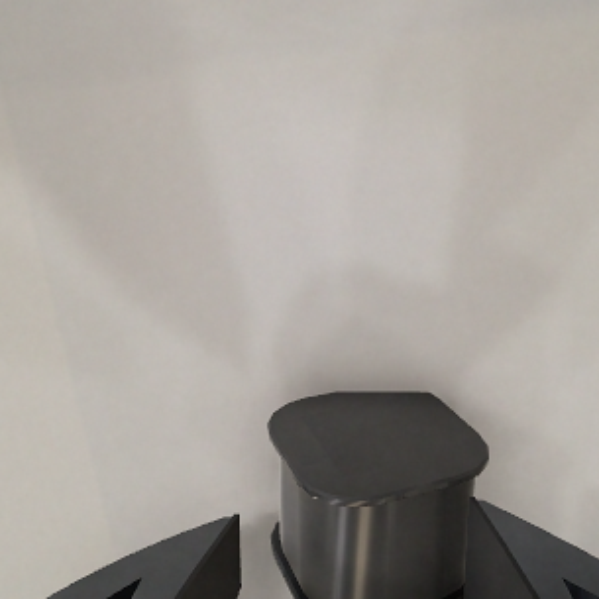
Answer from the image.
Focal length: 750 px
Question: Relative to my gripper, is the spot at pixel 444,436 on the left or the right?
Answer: Right.

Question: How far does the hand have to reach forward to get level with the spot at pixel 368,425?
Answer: ~1.3 cm.

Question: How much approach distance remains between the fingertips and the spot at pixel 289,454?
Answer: ~0.6 cm.

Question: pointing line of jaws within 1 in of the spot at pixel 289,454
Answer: Yes.

